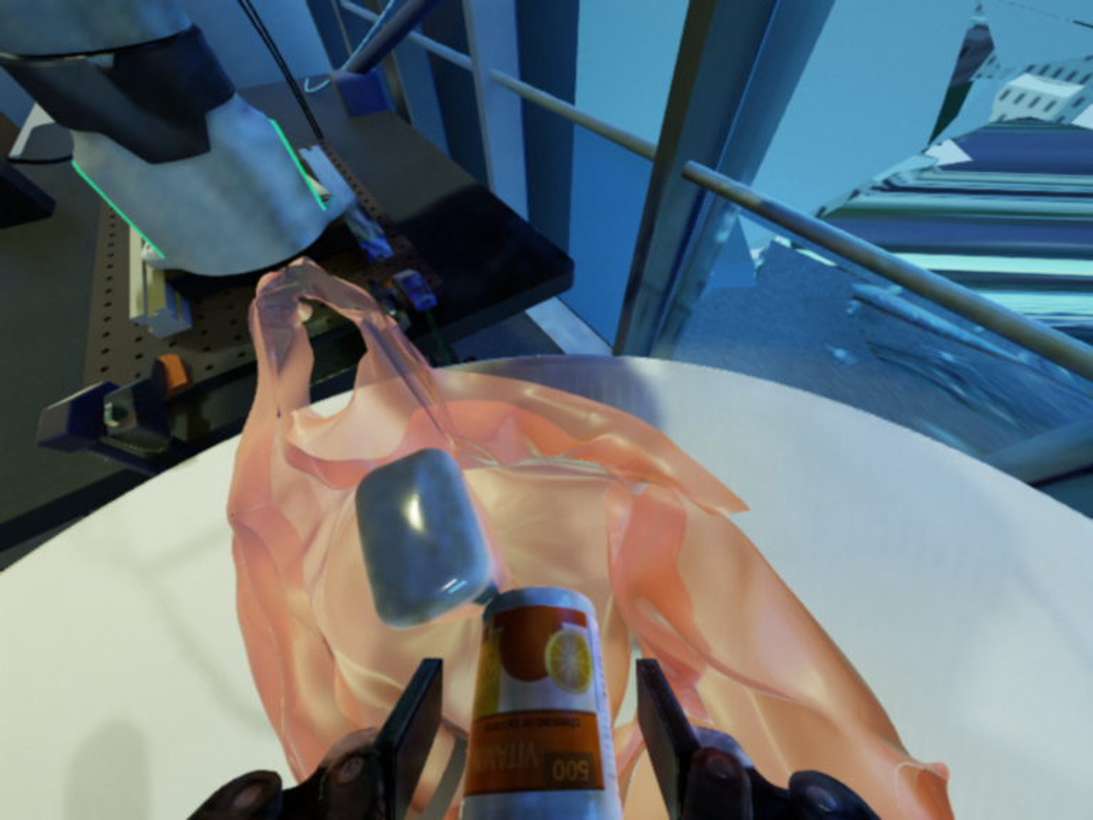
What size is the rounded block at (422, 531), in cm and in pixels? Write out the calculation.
Physical size ≈ 6.4 cm
Edges: (398, 458), (452, 620)
Size in the image = √((452 - 398)² + (620 - 458)²) = 171 px
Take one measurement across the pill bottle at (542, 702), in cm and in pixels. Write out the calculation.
Physical size ≈ 5.2 cm
Edges: (472, 702), (607, 702)
Size in the image = 607 - 472 = 135 px
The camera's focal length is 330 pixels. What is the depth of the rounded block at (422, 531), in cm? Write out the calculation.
Depth = focal length · physical size / size in the image = 330 · 6.4 / 171 = 12.4 cm
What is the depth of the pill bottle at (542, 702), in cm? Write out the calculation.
Depth = focal length · physical size / size in the image = 330 · 5.2 / 135 = 12.7 cm
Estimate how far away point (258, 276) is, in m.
0.35
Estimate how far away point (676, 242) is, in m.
1.01
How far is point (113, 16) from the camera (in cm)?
20.2
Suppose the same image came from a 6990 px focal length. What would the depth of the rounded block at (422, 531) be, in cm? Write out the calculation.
Depth = focal length · physical size / size in the image = 6990 · 6.4 / 171 = 261.6 cm
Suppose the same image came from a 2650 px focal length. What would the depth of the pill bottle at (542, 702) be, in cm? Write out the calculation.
Depth = focal length · physical size / size in the image = 2650 · 5.2 / 135 = 102.1 cm
